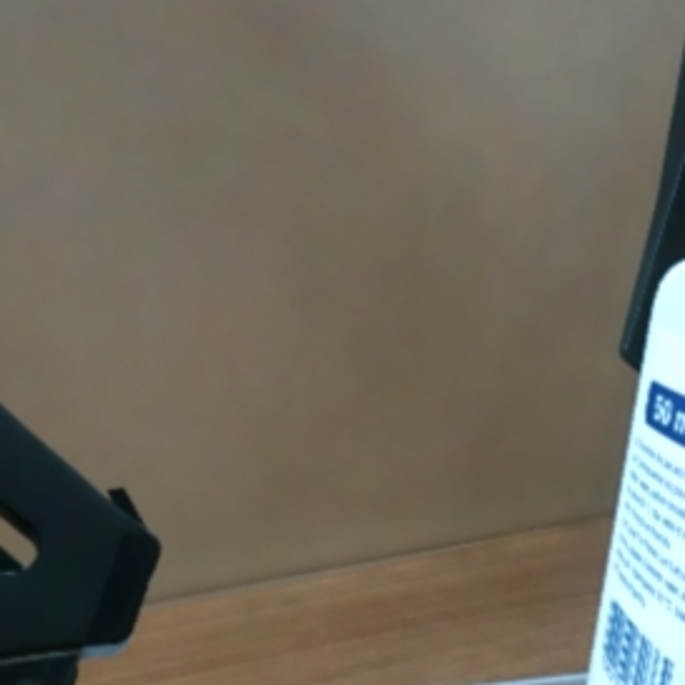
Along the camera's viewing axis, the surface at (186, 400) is 557 mm out.
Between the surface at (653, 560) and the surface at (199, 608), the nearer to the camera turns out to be the surface at (653, 560).
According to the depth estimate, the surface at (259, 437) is 579 mm from the camera.
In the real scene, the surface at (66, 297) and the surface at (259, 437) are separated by 158 mm, point to point.
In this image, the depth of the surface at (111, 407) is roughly 539 mm.
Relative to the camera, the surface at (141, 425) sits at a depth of 547 mm.
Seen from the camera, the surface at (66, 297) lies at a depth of 522 mm.
